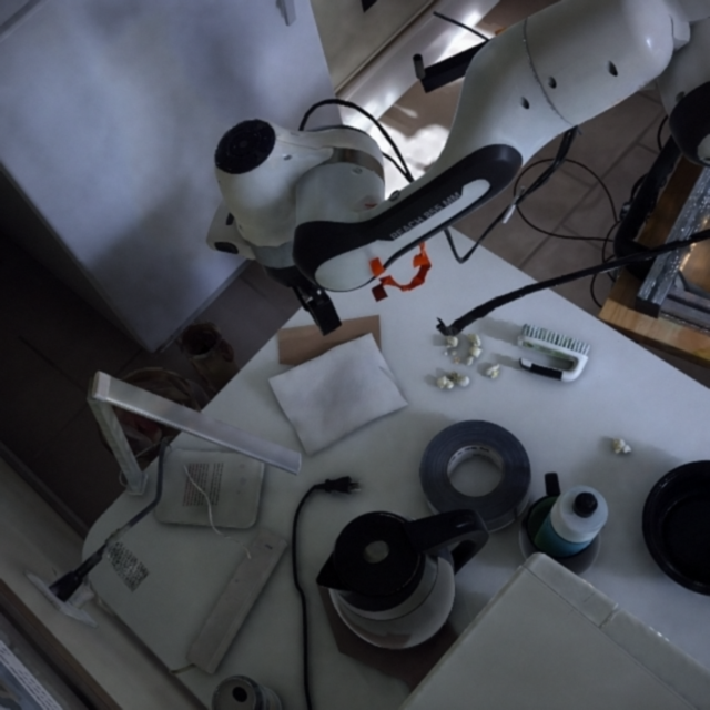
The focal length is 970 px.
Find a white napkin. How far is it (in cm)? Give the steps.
Position in the image: (351, 395)
Edges: (288, 417), (387, 365)
Span in the image = √((387 - 288)² + (417 - 365)²) = 112 px
True span ≈ 17.1 cm
Distance from the camera = focal length × true span / span in the image = 970 × 17.1 / 112 = 148.1 cm
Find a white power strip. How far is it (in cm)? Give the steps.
Position in the image: (209, 657)
Edges: (198, 666), (275, 534)
Span in the image = √((275 - 198)² + (666 - 534)²) = 153 px
True span ≈ 20.5 cm
Distance from the camera = focal length × true span / span in the image = 970 × 20.5 / 153 = 130.0 cm
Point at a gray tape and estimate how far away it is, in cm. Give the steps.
Position in the image: (490, 507)
Edges: (422, 454), (531, 491)
Span in the image = √((531 - 422)² + (491 - 454)²) = 115 px
True span ≈ 15.9 cm
Distance from the camera = focal length × true span / span in the image = 970 × 15.9 / 115 = 134.1 cm
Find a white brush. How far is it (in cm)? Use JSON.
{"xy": [547, 347], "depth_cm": 144.1}
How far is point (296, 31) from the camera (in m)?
2.118
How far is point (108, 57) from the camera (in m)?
1.763
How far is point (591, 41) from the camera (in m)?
0.844
